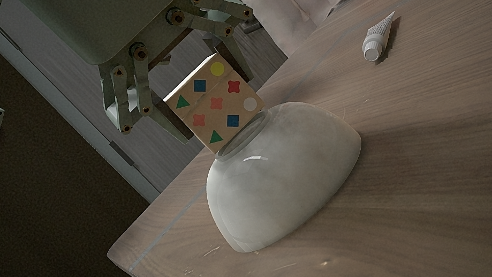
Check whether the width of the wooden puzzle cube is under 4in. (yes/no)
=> Yes.
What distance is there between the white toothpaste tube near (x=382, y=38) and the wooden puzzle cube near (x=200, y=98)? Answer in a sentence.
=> I'd say 9.8in.
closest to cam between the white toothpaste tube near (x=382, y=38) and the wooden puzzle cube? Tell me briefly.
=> the wooden puzzle cube
